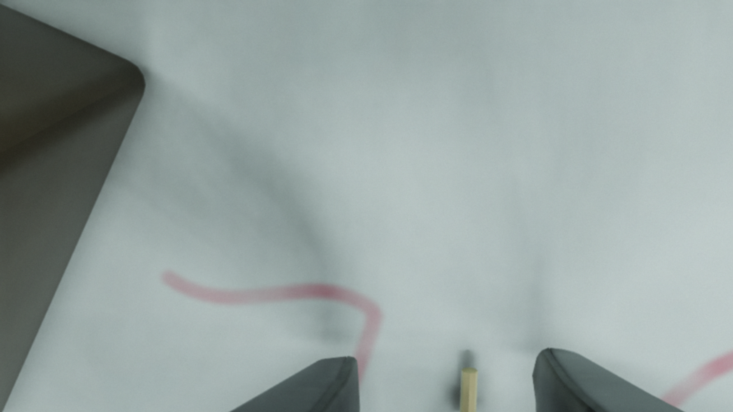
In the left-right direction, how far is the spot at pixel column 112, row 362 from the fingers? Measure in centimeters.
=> 4.8 cm to the left, more or less.
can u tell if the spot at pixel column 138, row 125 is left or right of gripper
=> Hmm, left.
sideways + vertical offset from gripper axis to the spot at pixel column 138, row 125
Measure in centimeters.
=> Move the gripper 4.0 cm to the left and 3.3 cm up.
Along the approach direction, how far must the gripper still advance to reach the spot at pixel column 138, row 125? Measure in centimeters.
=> About 1.2 cm, forward only.
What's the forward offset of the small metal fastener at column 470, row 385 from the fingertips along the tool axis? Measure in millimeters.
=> The small metal fastener at column 470, row 385: 6 mm.
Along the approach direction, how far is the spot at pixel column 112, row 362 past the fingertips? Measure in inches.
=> Approximately 0.4 in.
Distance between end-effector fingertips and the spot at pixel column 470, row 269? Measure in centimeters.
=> It measures 1.7 cm.
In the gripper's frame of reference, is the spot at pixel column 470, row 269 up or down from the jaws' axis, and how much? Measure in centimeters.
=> The gripper's vertical error to the spot at pixel column 470, row 269, expressed in its own frame, is 1.3 cm up.
